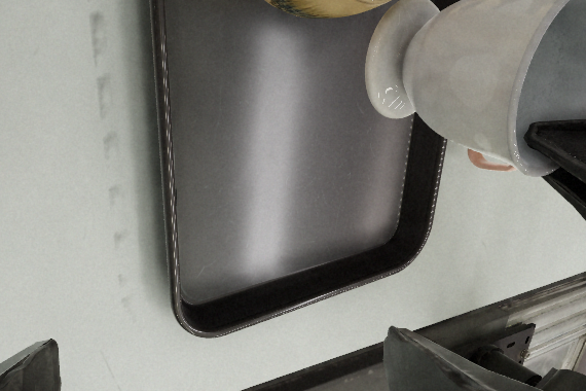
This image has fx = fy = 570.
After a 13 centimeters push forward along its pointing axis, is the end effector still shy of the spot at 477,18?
yes

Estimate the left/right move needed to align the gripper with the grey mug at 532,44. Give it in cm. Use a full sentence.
The lateral shift required before the jaws line up with the grey mug at 532,44 is 13.0 centimeters right.

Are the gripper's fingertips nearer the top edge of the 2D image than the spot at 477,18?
No.

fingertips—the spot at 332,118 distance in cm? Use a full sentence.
The spot at 332,118 is located 28.8 centimeters from the end effector's fingertips.

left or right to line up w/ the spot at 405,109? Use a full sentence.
The side of the gripper that the spot at 405,109 is on is the right.

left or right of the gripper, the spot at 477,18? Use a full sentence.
Relative to the end effector, the spot at 477,18 falls on the right.

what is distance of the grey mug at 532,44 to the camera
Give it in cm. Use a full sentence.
The estimated depth of the grey mug at 532,44 from the camera is 23.1 centimeters.

